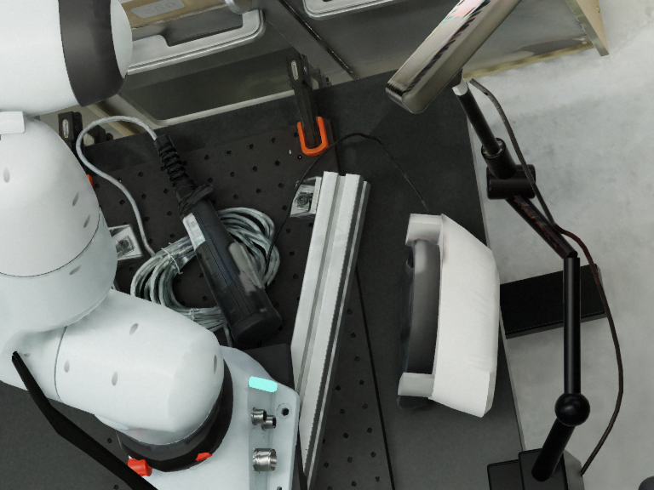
Query: How much distance separates the camera from the spot at pixel [263, 239]?
Result: 266 cm
Query: How much distance separates the camera from the grey cable at [171, 257]?
Result: 268 cm
Query: How much distance separates the camera from the black handheld controller at [241, 306]?
Result: 261 cm
Query: How much distance separates the camera from the headset at [463, 324]?
Result: 245 cm
Query: How much distance separates the camera from the spot at pixel [79, 179]?
Result: 207 cm
Query: How much distance separates the camera from the spot at pixel [134, 105]?
Result: 333 cm
Query: Compare the depth of the spot at pixel [570, 96] and the spot at pixel [62, 279]; which is closer to the camera?
Result: the spot at pixel [62, 279]
